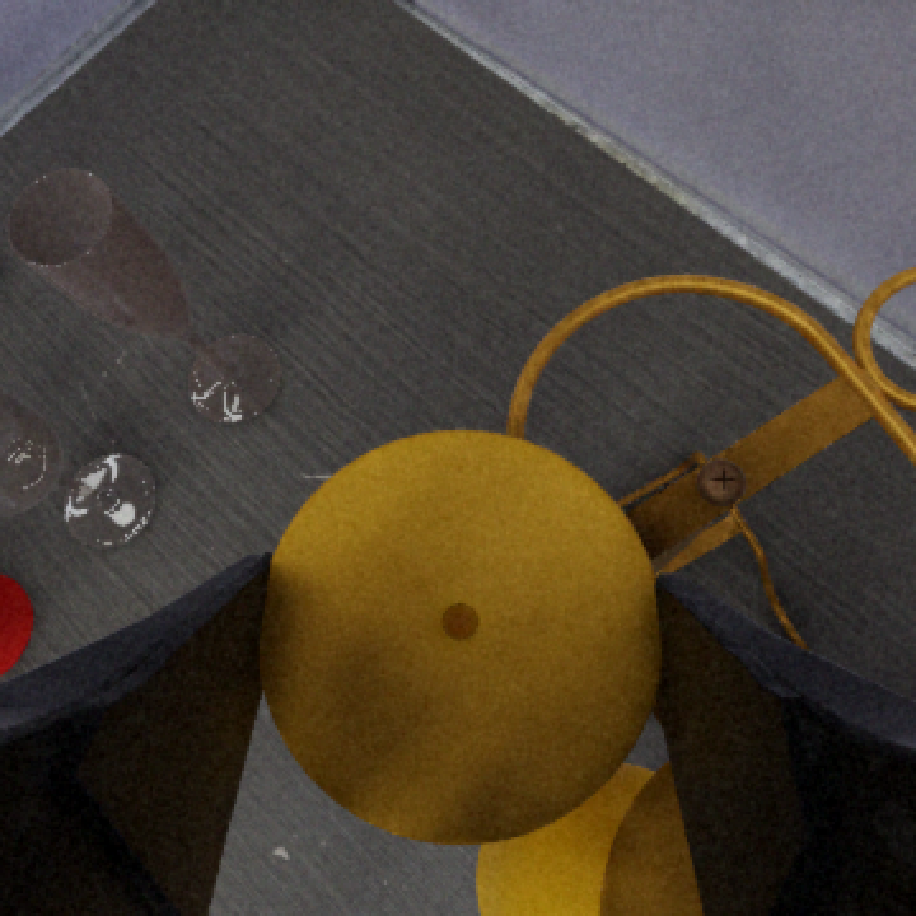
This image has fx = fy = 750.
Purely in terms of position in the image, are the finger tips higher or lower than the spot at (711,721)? higher
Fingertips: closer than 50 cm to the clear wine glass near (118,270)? yep
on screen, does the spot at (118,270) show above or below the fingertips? above
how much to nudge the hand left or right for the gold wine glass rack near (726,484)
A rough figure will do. right: 6 cm
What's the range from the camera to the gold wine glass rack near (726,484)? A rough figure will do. about 17 cm
